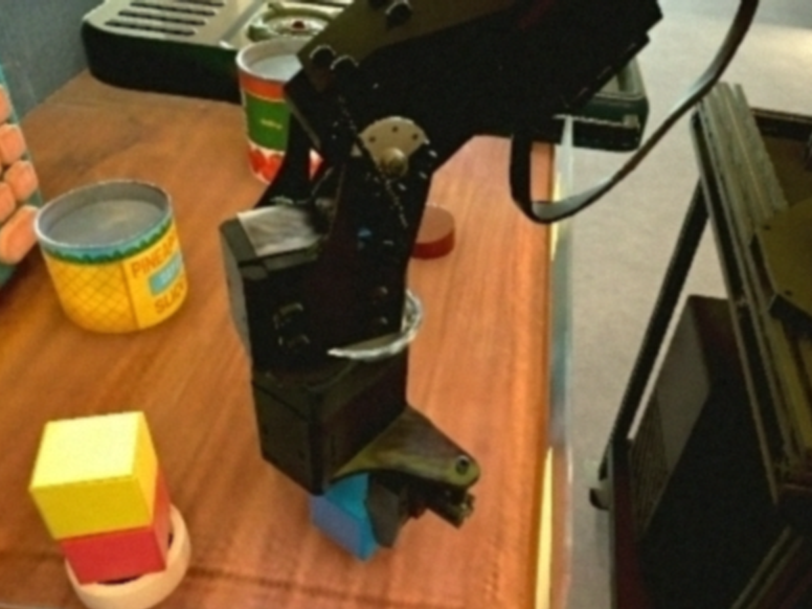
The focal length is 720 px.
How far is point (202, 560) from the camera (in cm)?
29.1
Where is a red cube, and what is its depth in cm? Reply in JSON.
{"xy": [140, 560], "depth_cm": 25.9}
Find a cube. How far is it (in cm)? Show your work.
Position in the image: (87, 479)
Edge pixels: (30, 483), (156, 467)
Apparent size = sqrt((156 - 30)^2 + (483 - 467)^2) = 127 px
Physical size ≈ 4.1 cm
Depth = focal length * physical size / apparent size = 720 * 4.1 / 127 = 23.2 cm
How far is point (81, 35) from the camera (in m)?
0.58
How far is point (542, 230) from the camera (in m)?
0.50
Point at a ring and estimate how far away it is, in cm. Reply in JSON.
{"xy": [125, 600], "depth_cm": 26.4}
